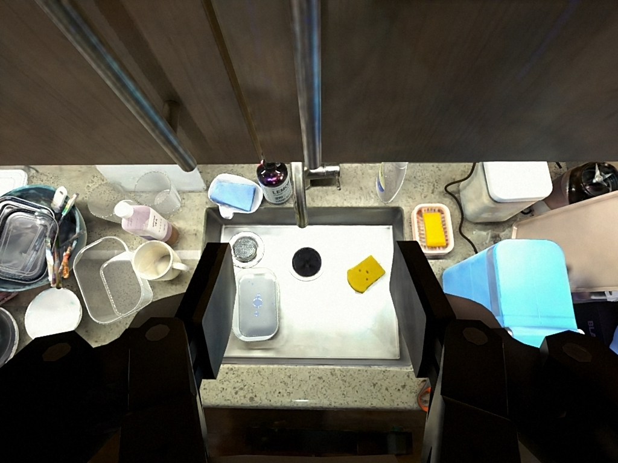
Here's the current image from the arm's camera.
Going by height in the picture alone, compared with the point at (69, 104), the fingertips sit lower.
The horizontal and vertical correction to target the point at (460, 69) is 0.084 meters to the right and 0.053 meters up.
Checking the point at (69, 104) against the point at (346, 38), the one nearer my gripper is the point at (346, 38).
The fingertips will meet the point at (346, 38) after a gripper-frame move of 0.018 meters to the right, 0.068 meters up and 0.098 meters forward.
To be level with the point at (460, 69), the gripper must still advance 0.112 meters.
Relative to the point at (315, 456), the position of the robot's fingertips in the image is higher.
